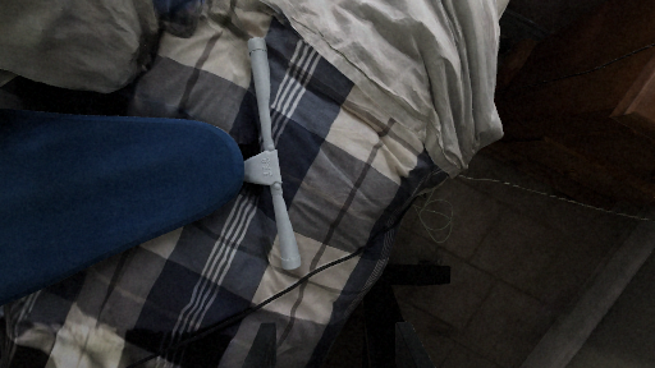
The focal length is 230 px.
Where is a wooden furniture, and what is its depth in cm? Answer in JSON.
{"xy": [586, 168], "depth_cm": 68.4}
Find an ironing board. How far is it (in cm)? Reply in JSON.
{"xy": [63, 208], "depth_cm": 33.4}
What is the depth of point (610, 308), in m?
0.888
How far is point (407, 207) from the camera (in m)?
0.495
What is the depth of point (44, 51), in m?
0.262
